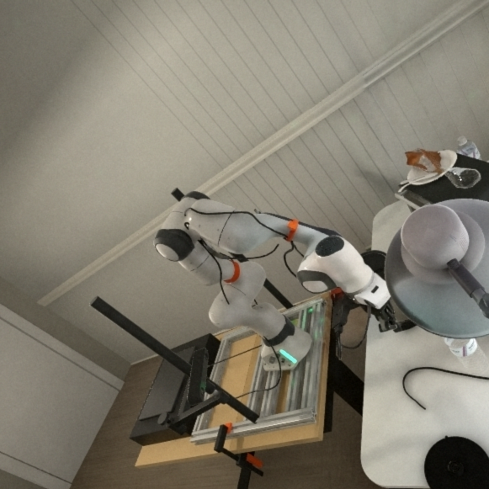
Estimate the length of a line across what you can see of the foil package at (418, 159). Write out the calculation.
True size ~ 12.9 cm
Endpoints: (406, 157), (440, 163)
Apparent size = sqrt((440 - 406)**2 + (163 - 157)**2) = 35 px
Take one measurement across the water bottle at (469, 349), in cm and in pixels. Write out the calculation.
True size ~ 6.1 cm
Endpoints: (457, 359), (477, 343)
Apparent size = sqrt((477 - 457)**2 + (359 - 343)**2) = 26 px
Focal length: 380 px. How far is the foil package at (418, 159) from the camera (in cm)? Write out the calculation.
Distance from the camera = focal length * true size / apparent size = 380 * 12.9 / 35 = 140.1 cm
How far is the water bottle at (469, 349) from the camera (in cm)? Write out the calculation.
Distance from the camera = focal length * true size / apparent size = 380 * 6.1 / 26 = 89.2 cm
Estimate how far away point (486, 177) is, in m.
1.155
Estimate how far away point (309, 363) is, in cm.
137.9
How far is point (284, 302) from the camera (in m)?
1.677
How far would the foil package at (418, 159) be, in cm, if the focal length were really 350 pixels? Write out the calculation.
Distance from the camera = focal length * true size / apparent size = 350 * 12.9 / 35 = 129.0 cm
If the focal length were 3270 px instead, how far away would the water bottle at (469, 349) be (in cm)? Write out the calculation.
Distance from the camera = focal length * true size / apparent size = 3270 * 6.1 / 26 = 767.2 cm
